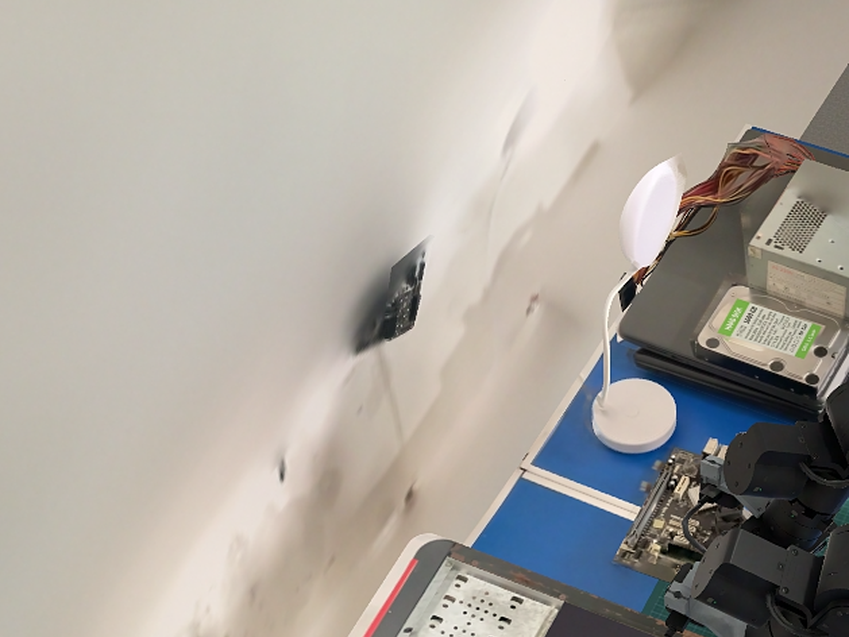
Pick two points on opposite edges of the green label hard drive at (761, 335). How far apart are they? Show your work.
Real size ~ 15.2 cm
Edge pixels: (710, 317), (837, 363)
Apparent size = sqrt((837 - 710)**2 + (363 - 317)**2) = 135 px
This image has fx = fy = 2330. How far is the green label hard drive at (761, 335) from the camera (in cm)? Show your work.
Depth = focal length * real size / apparent size = 2330 * 15.2 / 135 = 262.3 cm
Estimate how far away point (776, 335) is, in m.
2.595
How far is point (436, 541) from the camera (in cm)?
233.6
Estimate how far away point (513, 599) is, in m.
2.293
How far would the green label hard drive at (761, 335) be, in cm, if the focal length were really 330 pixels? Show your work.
Depth = focal length * real size / apparent size = 330 * 15.2 / 135 = 37.2 cm
